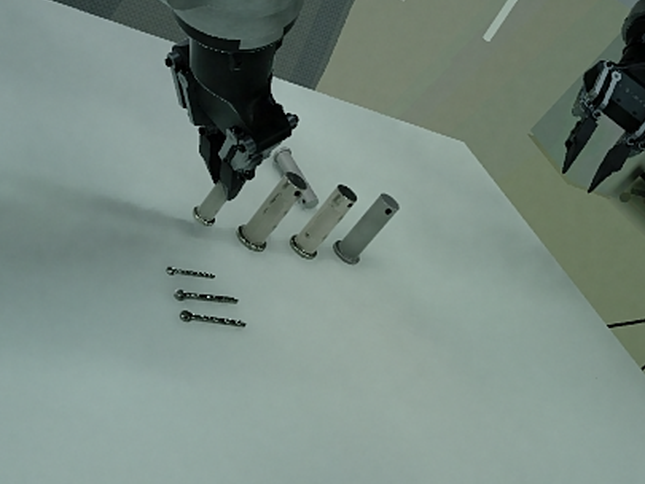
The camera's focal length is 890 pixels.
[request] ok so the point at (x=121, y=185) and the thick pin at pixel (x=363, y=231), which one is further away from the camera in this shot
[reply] the thick pin at pixel (x=363, y=231)
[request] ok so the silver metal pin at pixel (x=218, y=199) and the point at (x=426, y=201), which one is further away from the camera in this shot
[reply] the point at (x=426, y=201)
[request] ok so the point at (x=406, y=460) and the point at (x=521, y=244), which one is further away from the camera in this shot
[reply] the point at (x=521, y=244)
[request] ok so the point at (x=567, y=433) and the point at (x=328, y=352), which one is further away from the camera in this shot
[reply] the point at (x=567, y=433)
